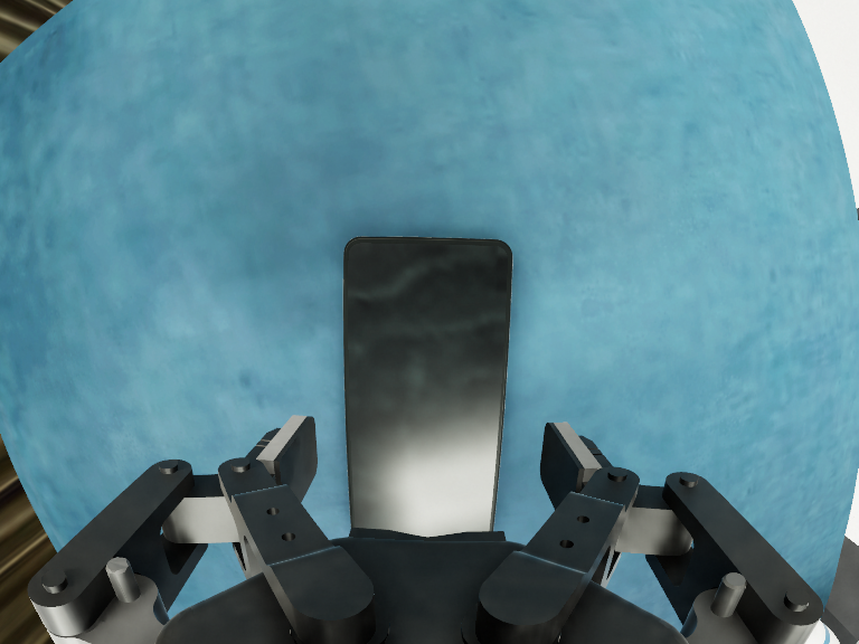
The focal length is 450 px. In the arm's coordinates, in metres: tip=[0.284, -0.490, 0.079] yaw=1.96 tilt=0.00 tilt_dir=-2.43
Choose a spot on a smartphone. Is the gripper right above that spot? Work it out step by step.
Smartphone: at (454, 391)
Where the gripper would land: (430, 401)
Offset right in the image: about 0.010 m
Offset up in the image: about 0.005 m
Image right, in the arm's axes = (cos(yaw), sin(yaw)) = (cos(1.96), sin(1.96)) = (-0.379, 0.925)
Image up, in the arm's axes = (-sin(yaw), cos(yaw)) = (-0.925, -0.379)
Move = offset right * image right + offset up * image up = 0.010 * (-0.379, 0.925) + 0.005 * (-0.925, -0.379) = (-0.008, 0.007) m
New position = tip + move = (0.284, -0.490) + (-0.008, 0.007) = (0.276, -0.483) m
Length of the move = sqrt((-0.008)^2 + 0.007^2) = 0.011 m
Lined up (within 0.02 m)? 0.011 < 0.02, so yes
